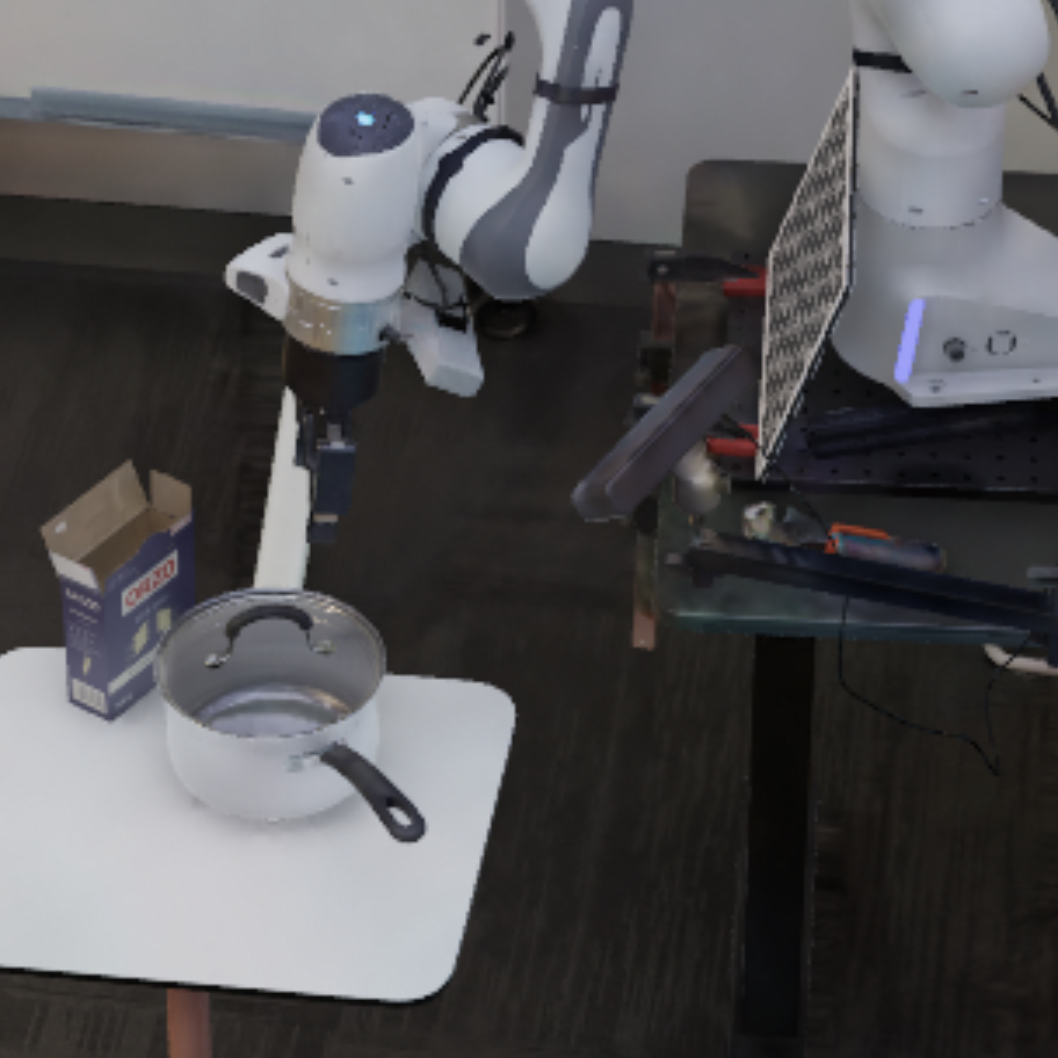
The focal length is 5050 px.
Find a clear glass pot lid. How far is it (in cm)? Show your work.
Pixel: (252, 669)
Edges: (160, 666), (378, 666)
Size in pixels = 378 - 160 = 218 px
Real size ~ 16.4 cm
Depth = focal length * real size / size in pixels = 5050 * 16.4 / 218 = 379.9 cm
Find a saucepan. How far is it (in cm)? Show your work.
Pixel: (238, 781)
Edges: (171, 753), (375, 704)
Size in pixels = sqrt((375 - 171)**2 + (753 - 704)**2) = 210 px
Real size ~ 16.0 cm
Depth = focal length * real size / size in pixels = 5050 * 16.0 / 210 = 384.8 cm
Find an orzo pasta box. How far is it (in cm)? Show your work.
Pixel: (106, 562)
Edges: (110, 473), (145, 695)
Size in pixels = sqrt((145 - 110)**2 + (695 - 473)**2) = 225 px
Real size ~ 17.9 cm
Depth = focal length * real size / size in pixels = 5050 * 17.9 / 225 = 401.8 cm
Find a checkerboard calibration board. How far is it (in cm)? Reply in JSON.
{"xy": [809, 245], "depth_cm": 395.9}
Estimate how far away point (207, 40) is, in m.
4.817
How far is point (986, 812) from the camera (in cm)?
472.1
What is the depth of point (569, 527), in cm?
508.3
